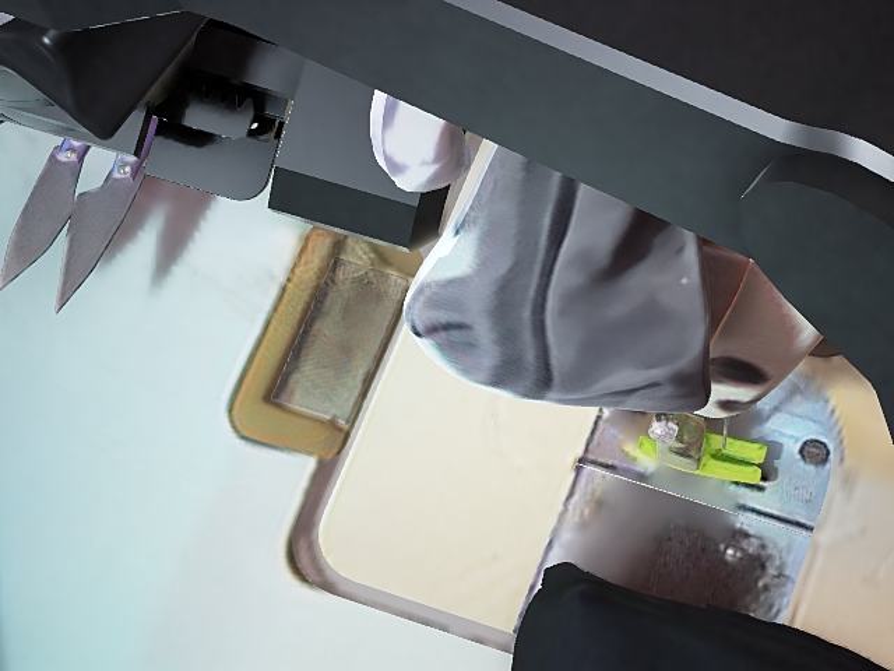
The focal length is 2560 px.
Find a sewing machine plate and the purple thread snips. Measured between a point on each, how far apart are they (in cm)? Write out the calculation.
Sewing machine plate: pixel (720, 558), depth ≈ 64.8 cm
Purple thread snips: pixel (104, 206), depth ≈ 65.7 cm
Gap in the image plane ≈ 18.1 cm
Depth gap = 65.7 − 64.8 = 0.9 cm
Straight-line distance = √(gap in the image plane² + depth gap²) = √(18.1² + 0.9²) = 18.1 cm
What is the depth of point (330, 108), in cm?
57.4
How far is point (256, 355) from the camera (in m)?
0.683
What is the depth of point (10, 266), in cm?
64.8
